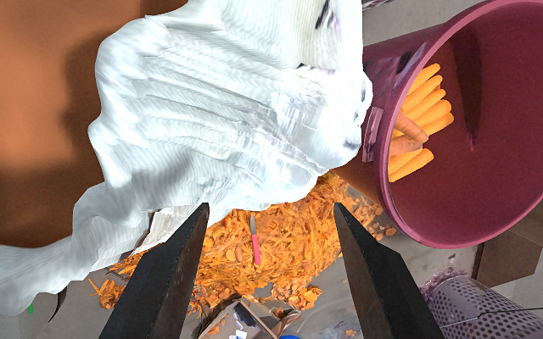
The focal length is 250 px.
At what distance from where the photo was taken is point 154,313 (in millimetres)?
62

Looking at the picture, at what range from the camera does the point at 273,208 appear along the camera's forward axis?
78.2 cm

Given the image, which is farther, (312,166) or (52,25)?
(312,166)

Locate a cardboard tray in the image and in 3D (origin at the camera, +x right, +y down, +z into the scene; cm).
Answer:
(230, 330), at (-17.5, 68.5, 107.0)

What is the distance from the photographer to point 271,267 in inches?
32.25

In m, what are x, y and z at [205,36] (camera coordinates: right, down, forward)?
(-0.037, -0.075, 0.141)

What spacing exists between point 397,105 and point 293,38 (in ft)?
0.806

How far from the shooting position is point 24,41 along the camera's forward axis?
0.486ft

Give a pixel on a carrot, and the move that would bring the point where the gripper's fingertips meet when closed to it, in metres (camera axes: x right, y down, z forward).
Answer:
(408, 128), offset (0.328, -0.114, 0.489)

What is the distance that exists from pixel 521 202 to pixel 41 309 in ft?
4.002

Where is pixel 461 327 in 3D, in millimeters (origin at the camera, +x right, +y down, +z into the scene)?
(891, 740, 1174)

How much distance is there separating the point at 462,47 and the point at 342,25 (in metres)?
0.513

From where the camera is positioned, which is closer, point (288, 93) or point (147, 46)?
point (147, 46)

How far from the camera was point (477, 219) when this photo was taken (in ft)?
1.831

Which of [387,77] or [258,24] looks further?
[387,77]

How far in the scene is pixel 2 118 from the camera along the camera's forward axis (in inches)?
6.15

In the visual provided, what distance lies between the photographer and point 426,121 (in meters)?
0.673

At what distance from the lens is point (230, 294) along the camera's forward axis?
3.459 ft

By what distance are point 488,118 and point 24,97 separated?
0.851 meters
